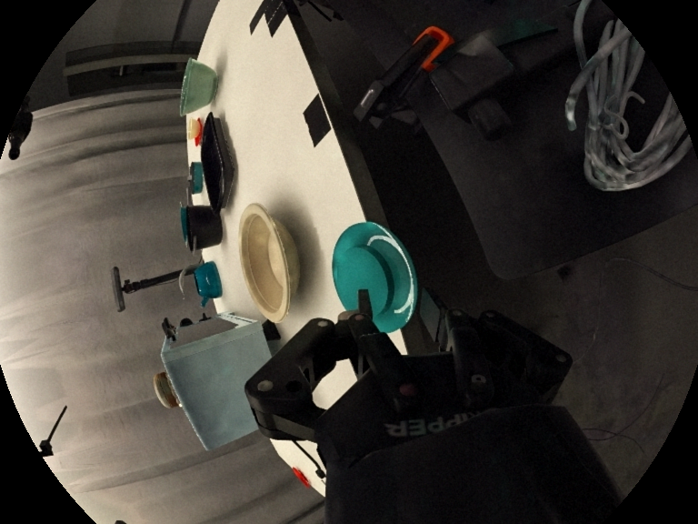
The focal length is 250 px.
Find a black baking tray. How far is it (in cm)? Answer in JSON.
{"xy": [217, 161], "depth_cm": 51.3}
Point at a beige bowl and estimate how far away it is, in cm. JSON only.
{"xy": [257, 249], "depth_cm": 36.3}
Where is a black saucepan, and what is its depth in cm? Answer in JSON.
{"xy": [199, 222], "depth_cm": 50.7}
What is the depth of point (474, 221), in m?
0.179
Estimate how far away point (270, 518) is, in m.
0.836
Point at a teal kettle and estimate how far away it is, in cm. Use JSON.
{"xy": [210, 289], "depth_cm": 67.6}
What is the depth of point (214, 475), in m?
0.807
